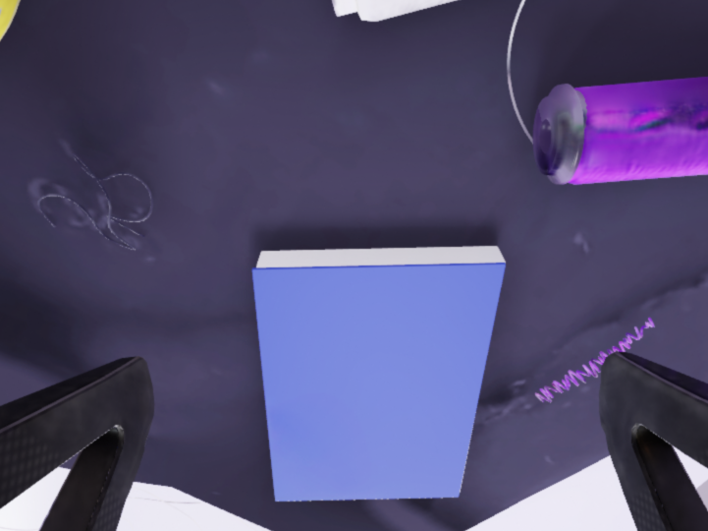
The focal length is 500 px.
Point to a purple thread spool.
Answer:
(603,128)

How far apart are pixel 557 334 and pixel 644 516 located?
0.208 feet

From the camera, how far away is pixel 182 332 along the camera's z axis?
0.146 m

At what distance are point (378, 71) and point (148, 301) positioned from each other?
0.284 feet

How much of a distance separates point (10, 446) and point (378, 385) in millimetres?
94

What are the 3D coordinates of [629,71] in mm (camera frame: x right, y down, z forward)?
(60, -42, 109)

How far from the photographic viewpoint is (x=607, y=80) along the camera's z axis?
0.110 meters

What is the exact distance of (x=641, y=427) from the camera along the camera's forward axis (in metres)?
0.091

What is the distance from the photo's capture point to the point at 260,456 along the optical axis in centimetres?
17.4

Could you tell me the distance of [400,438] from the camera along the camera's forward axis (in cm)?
15.5

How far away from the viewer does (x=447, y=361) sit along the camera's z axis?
0.139 m

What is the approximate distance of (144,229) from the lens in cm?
12.8

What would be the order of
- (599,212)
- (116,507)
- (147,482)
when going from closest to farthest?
(116,507)
(599,212)
(147,482)

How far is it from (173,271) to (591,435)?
14.4cm

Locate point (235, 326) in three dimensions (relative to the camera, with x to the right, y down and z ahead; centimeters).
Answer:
(-3.4, 1.8, 14.5)

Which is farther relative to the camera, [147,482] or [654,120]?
[147,482]

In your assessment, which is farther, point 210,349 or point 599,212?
point 210,349

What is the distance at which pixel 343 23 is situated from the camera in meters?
0.104

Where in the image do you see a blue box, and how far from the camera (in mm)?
(349, 383), 143 mm
